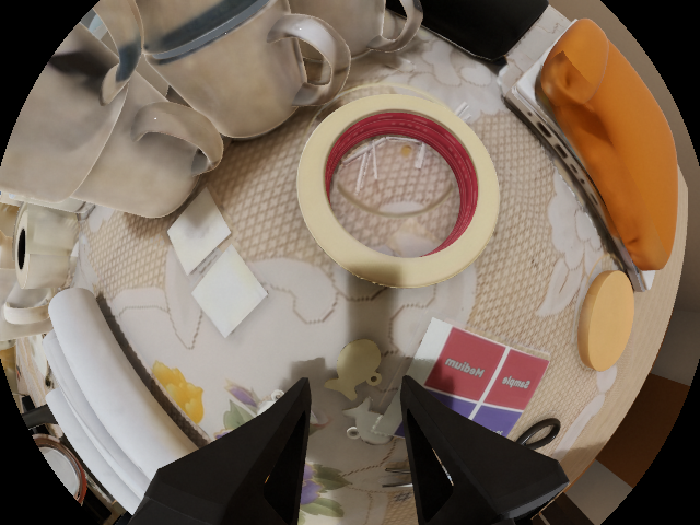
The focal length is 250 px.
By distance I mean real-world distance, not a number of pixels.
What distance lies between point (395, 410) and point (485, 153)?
0.162 metres

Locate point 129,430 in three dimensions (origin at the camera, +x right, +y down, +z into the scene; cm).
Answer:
(-15.2, 11.6, 9.5)

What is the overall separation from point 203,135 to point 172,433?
0.193 metres

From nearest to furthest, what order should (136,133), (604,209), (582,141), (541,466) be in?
(541,466) < (136,133) < (582,141) < (604,209)

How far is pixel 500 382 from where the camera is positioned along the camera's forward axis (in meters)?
0.135

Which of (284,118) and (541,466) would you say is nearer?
(541,466)

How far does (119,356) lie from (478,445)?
0.737 feet

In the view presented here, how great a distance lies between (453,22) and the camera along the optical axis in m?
0.123

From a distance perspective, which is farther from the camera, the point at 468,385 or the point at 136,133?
the point at 468,385

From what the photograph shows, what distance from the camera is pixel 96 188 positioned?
73 mm

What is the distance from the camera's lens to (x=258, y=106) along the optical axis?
114 millimetres

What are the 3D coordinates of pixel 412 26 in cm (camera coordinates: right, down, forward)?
(3.8, -14.2, 9.9)

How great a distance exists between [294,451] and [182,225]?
151 mm

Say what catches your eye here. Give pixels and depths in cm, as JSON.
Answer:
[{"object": "white paper roll", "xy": [120, 417], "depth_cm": 9.6}, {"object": "masking tape roll", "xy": [349, 123], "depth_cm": 11.8}, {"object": "round coaster", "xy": [602, 303], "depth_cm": 12.3}, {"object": "pale yellow fish-shaped tag", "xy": [361, 360], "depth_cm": 13.7}, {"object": "small white square", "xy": [223, 302], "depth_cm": 14.0}]

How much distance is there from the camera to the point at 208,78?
79 millimetres

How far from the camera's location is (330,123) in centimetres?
11.9

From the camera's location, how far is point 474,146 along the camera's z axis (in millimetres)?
117

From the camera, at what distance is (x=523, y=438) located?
12.9 centimetres
